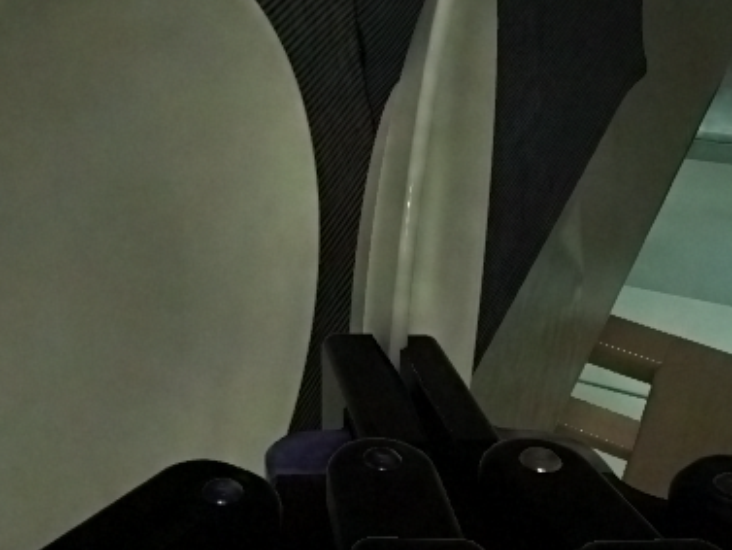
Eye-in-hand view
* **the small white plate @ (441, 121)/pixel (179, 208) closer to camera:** the small white plate @ (441, 121)
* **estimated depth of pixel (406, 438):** 14 centimeters
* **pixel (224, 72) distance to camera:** 29 centimeters
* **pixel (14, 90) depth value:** 23 centimeters
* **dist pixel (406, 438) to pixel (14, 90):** 14 centimeters
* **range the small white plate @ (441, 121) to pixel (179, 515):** 15 centimeters
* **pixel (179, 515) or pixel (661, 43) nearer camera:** pixel (179, 515)
